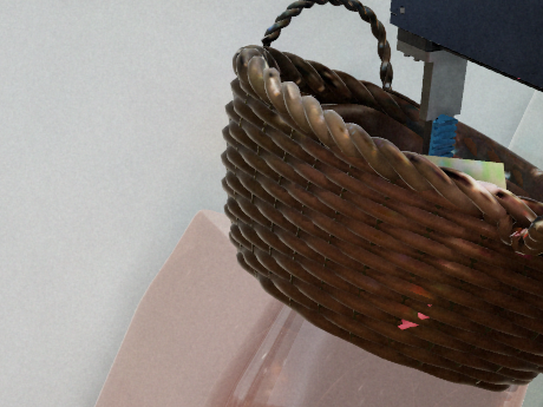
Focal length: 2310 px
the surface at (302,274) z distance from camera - 4.0 ft
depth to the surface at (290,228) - 4.1 ft
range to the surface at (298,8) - 4.6 ft
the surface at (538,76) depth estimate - 3.9 ft
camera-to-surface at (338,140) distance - 4.0 ft
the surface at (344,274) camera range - 4.0 ft
